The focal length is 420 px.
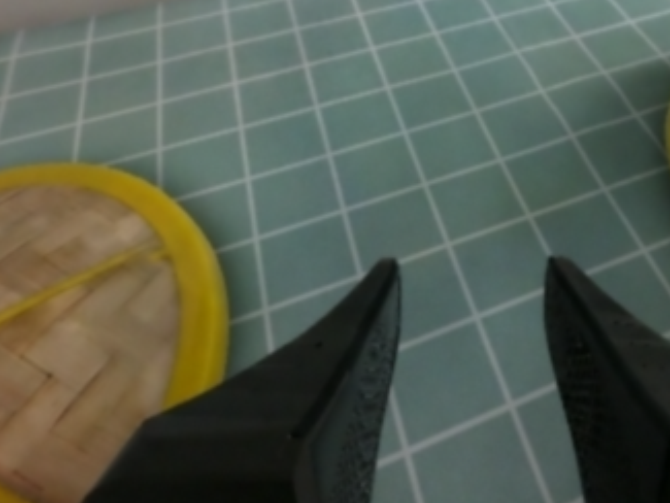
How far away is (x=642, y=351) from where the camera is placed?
0.06 m

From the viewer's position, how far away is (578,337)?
7.8 cm

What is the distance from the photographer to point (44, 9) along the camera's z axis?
1.123 feet

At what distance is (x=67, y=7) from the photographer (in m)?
0.34

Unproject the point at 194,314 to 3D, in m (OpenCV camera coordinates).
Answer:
(-0.052, 0.021, 0.218)

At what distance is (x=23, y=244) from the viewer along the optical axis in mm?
242

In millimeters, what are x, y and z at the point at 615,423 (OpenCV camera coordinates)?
(44, 26, 61)

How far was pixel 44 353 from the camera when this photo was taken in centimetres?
21.7

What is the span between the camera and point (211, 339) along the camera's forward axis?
214mm

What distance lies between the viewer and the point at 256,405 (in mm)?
63

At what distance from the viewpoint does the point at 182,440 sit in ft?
0.18
